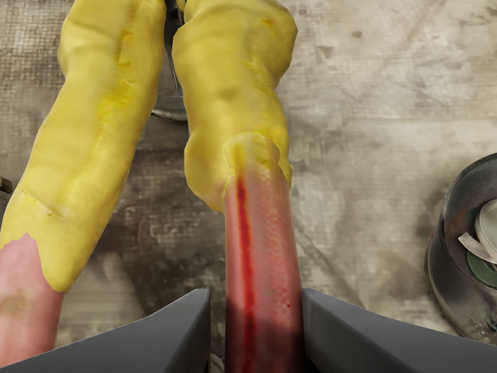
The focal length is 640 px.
Are my finger tips less than 35 centimetres off from the small green washer? True or false?
True.
